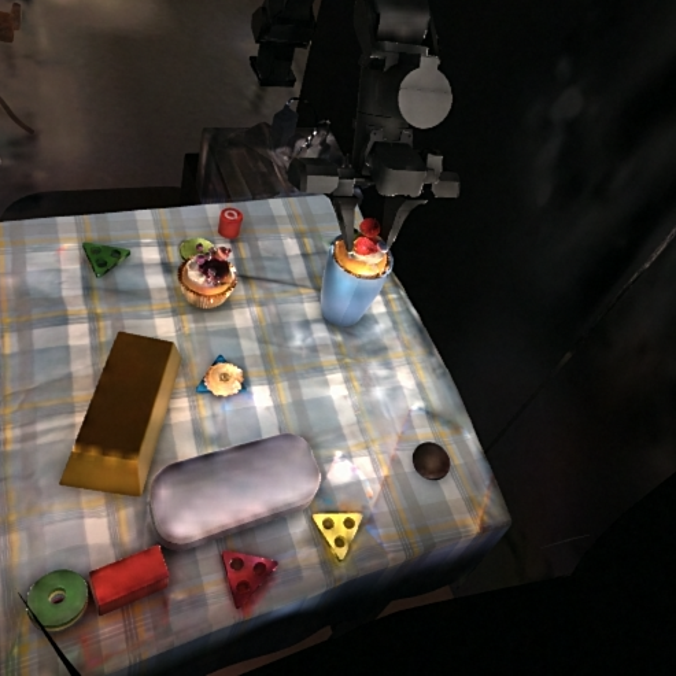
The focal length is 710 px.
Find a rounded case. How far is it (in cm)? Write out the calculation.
Position in the image: (215, 488)
Endpoints: (150, 515), (315, 461)
Apparent size = sqrt((315 - 150)**2 + (515 - 461)**2) = 174 px
Physical size ~ 16.0 cm
Distance = focal length * physical size / apparent size = 710 * 16.0 / 174 = 65.3 cm
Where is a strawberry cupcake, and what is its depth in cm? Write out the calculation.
Position in the image: (372, 261)
Endpoints: (343, 270), (382, 240)
Apparent size = sqrt((382 - 343)**2 + (270 - 240)**2) = 49 px
Physical size ~ 5.6 cm
Distance = focal length * physical size / apparent size = 710 * 5.6 / 49 = 81.1 cm
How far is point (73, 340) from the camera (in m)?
0.76
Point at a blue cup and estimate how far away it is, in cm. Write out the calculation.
Position in the image: (357, 298)
Endpoints: (323, 274), (378, 293)
Apparent size = sqrt((378 - 323)**2 + (293 - 274)**2) = 58 px
Physical size ~ 6.9 cm
Distance = focal length * physical size / apparent size = 710 * 6.9 / 58 = 84.5 cm
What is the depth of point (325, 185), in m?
0.74
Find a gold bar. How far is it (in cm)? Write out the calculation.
Position in the image: (102, 460)
Endpoints: (99, 490), (146, 336)
Apparent size = sqrt((146 - 99)**2 + (490 - 336)**2) = 161 px
Physical size ~ 15.8 cm
Distance = focal length * physical size / apparent size = 710 * 15.8 / 161 = 69.7 cm
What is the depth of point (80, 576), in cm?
59.4
